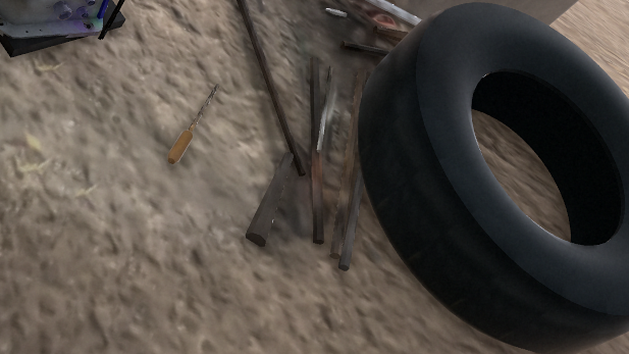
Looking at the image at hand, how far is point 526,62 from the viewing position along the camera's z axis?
1.626 m

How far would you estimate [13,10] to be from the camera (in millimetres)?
1217

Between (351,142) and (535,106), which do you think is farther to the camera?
(535,106)

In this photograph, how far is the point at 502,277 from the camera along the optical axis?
1.310 meters

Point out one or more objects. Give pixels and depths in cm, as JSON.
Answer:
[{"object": "screwdriver", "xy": [179, 150], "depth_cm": 128.2}, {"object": "dark metal rod", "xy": [253, 35], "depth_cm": 150.5}, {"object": "thin brown-grey rod", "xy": [348, 158], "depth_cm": 147.5}, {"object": "large black tyre", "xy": [597, 175], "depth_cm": 179.8}, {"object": "flat dark metal bar", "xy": [254, 232], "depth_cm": 128.2}]

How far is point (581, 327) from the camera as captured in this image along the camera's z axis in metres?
1.361

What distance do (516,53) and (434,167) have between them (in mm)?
407

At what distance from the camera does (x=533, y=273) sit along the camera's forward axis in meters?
1.305

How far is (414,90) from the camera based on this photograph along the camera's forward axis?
54.43 inches

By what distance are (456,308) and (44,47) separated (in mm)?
758

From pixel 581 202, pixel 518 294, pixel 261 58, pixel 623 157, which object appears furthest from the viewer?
pixel 581 202

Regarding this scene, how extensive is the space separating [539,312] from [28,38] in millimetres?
874

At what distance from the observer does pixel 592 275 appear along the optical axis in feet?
4.481

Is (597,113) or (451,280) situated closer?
(451,280)

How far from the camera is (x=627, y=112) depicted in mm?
1689

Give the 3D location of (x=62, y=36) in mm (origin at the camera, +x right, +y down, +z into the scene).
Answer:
(-375, -209, 1275)

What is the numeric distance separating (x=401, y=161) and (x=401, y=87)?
0.129 m

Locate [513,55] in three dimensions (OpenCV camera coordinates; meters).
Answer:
(0.372, -0.227, 1.604)
